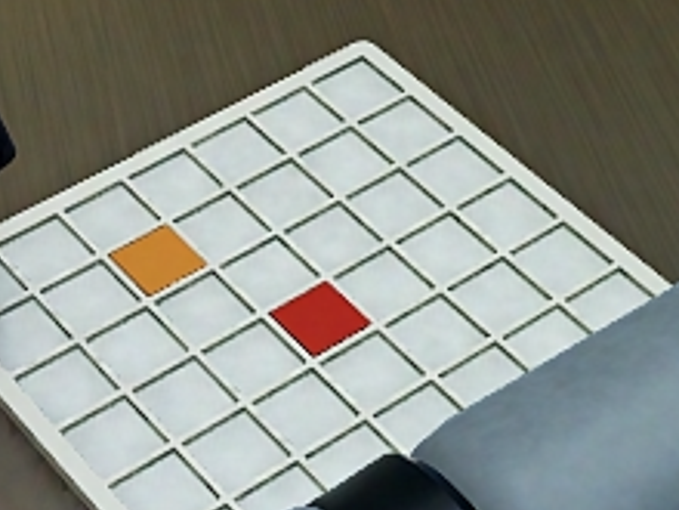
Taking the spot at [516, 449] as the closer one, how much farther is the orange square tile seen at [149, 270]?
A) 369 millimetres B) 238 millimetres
A) 369 millimetres
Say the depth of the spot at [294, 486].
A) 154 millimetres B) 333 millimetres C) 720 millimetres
C) 720 millimetres
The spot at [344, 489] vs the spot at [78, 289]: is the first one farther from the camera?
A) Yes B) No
B) No
